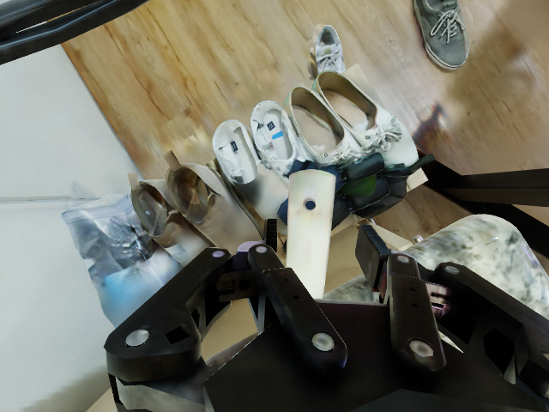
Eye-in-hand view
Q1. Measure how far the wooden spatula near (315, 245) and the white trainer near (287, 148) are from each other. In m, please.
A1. 0.415 meters

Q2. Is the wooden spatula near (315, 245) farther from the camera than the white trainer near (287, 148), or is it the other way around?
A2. the white trainer

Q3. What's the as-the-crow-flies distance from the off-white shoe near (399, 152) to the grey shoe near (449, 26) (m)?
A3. 0.671 meters

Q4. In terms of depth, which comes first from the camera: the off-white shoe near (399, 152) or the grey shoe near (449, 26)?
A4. the off-white shoe

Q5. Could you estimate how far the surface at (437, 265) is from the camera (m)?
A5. 0.119 meters

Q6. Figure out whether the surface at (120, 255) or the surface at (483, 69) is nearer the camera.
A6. the surface at (120, 255)

